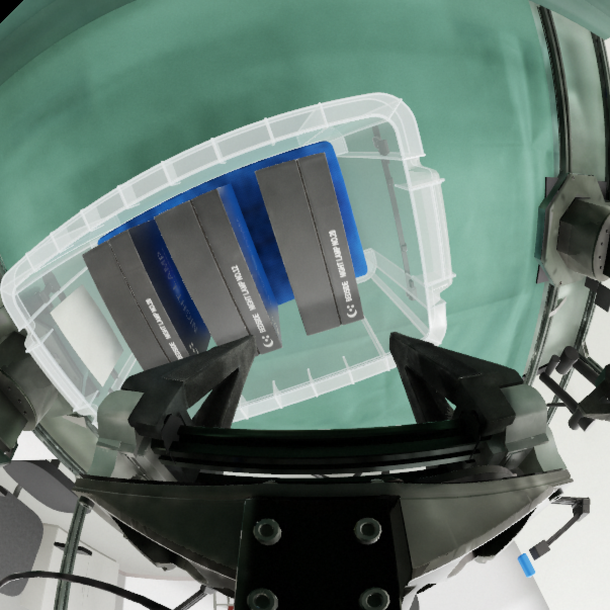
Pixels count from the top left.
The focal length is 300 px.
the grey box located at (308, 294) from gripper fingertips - 8.5 centimeters
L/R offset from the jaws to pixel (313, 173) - Left by 0.5 centimeters
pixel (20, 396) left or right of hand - Left
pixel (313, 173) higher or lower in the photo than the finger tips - Higher
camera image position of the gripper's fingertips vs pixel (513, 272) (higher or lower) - Lower
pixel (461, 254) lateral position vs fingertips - Right by 19.7 centimeters
